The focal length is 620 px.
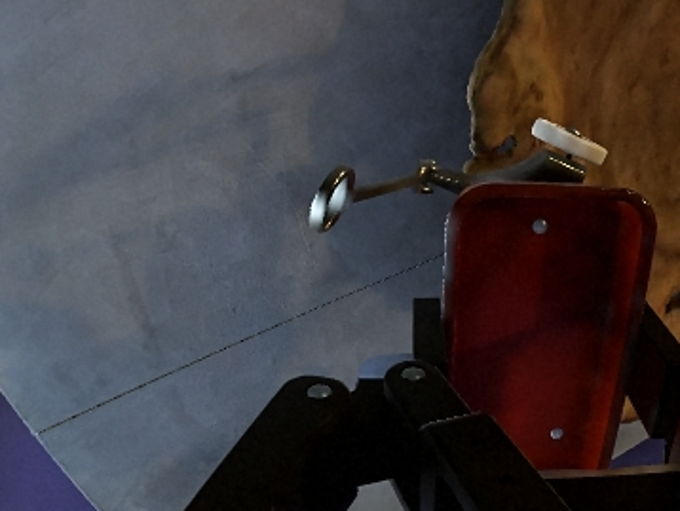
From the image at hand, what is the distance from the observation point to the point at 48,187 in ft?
0.652

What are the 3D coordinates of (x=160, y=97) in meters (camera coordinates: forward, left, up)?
(0.200, 0.061, 0.053)

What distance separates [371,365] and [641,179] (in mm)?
201

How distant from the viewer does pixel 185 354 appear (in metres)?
0.245

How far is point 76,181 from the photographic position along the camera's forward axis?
20.2cm

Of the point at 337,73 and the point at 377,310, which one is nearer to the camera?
the point at 337,73

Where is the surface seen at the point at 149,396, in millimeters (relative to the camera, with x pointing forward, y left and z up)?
(247, 81, -57)

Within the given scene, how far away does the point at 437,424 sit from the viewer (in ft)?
0.314

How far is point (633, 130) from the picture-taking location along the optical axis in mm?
255

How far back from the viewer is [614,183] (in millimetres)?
260

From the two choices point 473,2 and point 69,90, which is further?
point 473,2

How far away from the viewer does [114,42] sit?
186 mm

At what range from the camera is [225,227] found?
228mm

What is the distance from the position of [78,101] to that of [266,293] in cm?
10.4

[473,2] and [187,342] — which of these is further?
[187,342]

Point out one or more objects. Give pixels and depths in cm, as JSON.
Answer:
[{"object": "red toy wagon", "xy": [540, 344], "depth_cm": 16.1}]

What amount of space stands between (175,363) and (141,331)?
21 mm

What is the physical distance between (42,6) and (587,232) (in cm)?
17.6
